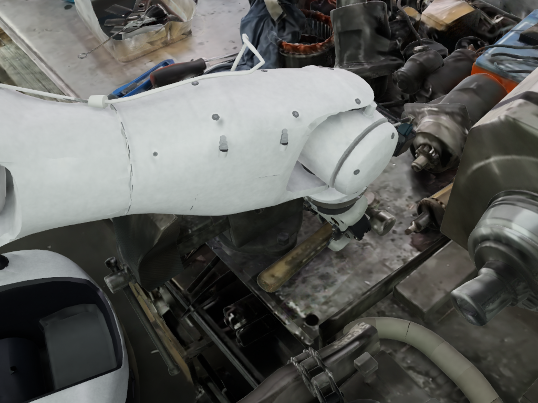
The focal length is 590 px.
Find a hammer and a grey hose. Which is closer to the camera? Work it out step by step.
Hammer: pixel (296, 261), depth ~ 71.2 cm
Grey hose: pixel (467, 379), depth ~ 59.8 cm
Depths: 59.8 < 71.2
Closer to the camera: grey hose
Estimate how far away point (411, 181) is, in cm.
82.5
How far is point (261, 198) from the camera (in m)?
0.469
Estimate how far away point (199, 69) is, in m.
1.022
